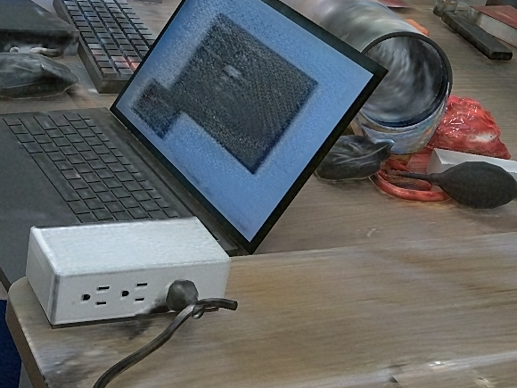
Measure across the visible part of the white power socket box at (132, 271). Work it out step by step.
Physical span ≈ 15.1 cm
Edge pixels: (27, 278), (229, 266)
Span in pixels = √((229 - 27)² + (278 - 266)²) = 202 px
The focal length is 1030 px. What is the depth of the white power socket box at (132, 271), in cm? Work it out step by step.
Distance from the camera = focal length × physical span / span in pixels = 1030 × 15.1 / 202 = 77.0 cm
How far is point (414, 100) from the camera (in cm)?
124.6
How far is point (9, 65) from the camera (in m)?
1.171
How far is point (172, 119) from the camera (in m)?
1.083
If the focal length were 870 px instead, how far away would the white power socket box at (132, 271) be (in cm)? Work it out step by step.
Distance from the camera = focal length × physical span / span in pixels = 870 × 15.1 / 202 = 65.0 cm
